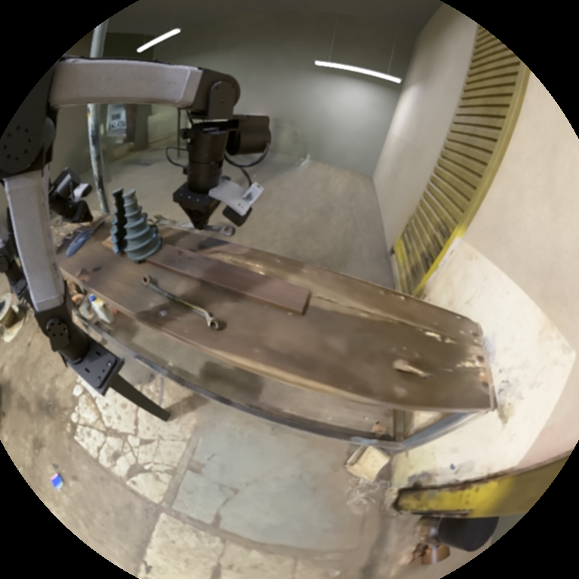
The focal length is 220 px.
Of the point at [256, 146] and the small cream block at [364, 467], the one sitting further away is the small cream block at [364, 467].
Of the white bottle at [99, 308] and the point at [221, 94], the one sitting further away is the white bottle at [99, 308].
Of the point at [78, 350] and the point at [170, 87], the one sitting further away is the point at [78, 350].
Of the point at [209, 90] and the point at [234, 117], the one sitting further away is the point at [234, 117].
